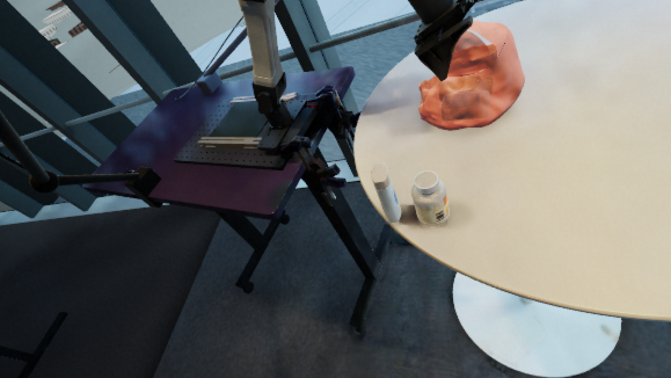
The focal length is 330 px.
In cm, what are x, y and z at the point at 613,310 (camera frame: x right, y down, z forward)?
(34.8, 15.2, 42.4)

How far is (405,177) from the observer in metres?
0.68

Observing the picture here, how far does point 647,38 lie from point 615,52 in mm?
64

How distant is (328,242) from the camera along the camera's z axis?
1.97 meters

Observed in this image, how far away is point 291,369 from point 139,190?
1118 mm

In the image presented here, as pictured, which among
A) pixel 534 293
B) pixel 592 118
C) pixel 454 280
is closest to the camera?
pixel 534 293

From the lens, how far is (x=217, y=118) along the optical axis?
113.8 cm

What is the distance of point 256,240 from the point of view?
1900 mm

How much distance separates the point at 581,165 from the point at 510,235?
18.2 centimetres

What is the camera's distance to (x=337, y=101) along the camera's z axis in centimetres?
95.7

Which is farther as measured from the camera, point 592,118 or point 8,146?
point 592,118

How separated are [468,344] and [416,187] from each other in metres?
1.15

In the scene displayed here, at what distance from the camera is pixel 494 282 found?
0.49m

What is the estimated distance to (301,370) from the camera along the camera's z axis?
1550mm

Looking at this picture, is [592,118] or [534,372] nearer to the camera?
[592,118]

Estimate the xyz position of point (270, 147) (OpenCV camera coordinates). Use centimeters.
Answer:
(-17.2, -10.7, 85.5)

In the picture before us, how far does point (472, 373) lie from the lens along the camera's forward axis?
1317 mm
